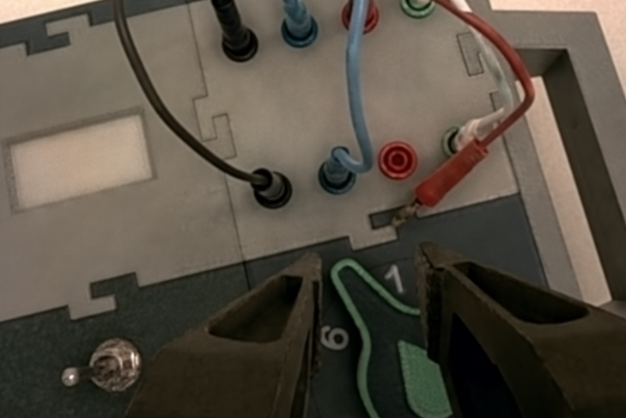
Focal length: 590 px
**how much further forward from the fingertips to the surface at (464, 28)
No need to be exact.**
0.10 meters.

**Gripper needs to go left or right to reach the surface at (464, 28)?**
Right.

**What is the vertical displacement of the surface at (464, 28) from the gripper axis in the gripper frame? No need to be exact.**
Up 0.04 meters.

